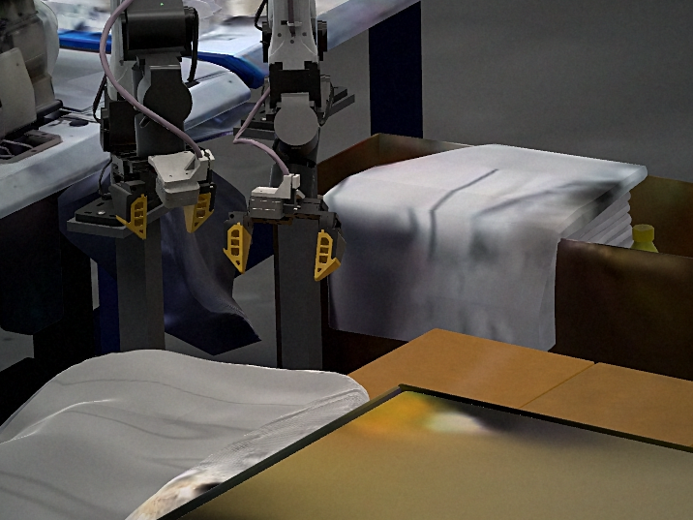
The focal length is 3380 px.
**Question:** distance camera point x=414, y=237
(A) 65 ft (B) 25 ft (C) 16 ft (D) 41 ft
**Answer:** C

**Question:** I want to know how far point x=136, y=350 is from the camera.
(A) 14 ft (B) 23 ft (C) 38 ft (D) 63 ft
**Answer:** A

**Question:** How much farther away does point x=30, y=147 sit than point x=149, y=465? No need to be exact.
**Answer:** 2 ft

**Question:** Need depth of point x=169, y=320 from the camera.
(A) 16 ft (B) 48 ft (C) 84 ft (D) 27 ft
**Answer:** A

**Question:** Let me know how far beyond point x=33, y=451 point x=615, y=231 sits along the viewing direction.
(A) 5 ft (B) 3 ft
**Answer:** B

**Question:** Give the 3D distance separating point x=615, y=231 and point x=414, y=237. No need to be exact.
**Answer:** 1 ft

